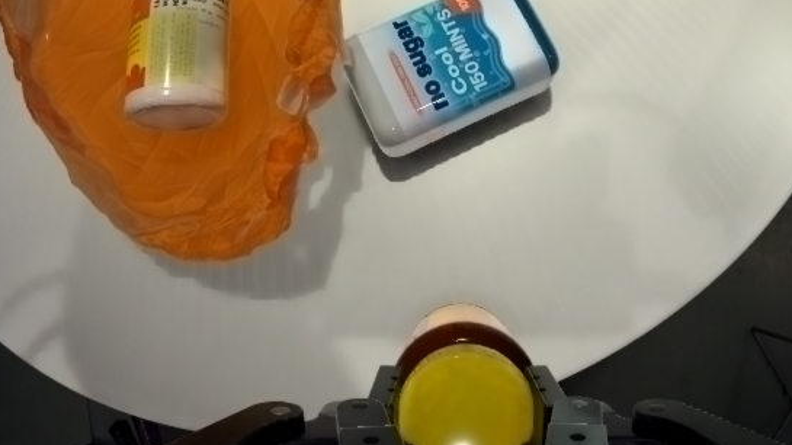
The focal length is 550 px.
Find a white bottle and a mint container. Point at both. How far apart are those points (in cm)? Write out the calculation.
White bottle: pixel (188, 3), depth: about 23.7 cm
Mint container: pixel (419, 74), depth: about 24.3 cm
Difference in the image plane: about 12.3 cm
Depth difference = 24.3 - 23.7 = 0.6 cm
Distance = sqrt(difference in the image plane^2 + depth difference^2) = sqrt(12.3^2 + 0.6^2) = 12.3 cm
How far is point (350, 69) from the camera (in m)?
0.245
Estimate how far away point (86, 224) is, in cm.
28.4
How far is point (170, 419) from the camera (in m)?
0.276
